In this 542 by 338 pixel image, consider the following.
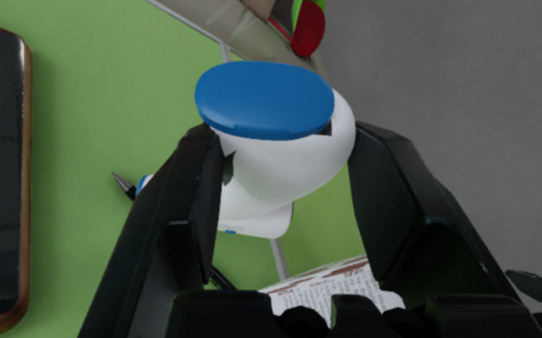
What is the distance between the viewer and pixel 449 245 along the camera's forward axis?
0.058 m

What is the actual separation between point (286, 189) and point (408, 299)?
5.1 cm

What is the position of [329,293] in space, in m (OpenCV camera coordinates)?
(0.044, 0.093, 0.229)

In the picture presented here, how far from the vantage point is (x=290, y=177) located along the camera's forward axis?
0.321 ft

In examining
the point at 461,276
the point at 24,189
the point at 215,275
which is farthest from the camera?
the point at 215,275

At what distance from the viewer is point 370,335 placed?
0.027 m

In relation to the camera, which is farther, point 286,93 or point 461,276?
point 286,93

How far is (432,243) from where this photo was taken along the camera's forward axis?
62 millimetres

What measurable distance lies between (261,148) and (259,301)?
0.056 m

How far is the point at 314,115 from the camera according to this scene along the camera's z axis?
0.076 meters

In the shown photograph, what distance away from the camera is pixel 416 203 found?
0.199 feet

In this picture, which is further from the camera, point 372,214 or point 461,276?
point 372,214

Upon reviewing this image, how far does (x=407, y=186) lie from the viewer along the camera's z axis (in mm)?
64

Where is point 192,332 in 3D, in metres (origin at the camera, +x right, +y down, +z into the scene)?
(-0.007, 0.014, 0.026)

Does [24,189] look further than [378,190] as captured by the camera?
Yes

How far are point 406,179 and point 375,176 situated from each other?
0.014 meters

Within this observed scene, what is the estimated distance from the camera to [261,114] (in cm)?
7.5

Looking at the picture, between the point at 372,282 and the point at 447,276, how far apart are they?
0.168 m

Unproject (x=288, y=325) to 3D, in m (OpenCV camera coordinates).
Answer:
(0.002, 0.015, 0.030)

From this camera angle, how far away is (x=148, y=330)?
5.0 centimetres

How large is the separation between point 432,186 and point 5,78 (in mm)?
217

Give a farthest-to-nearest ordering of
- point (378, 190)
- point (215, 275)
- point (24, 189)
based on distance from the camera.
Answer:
point (215, 275)
point (24, 189)
point (378, 190)

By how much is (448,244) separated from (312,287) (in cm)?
19.5
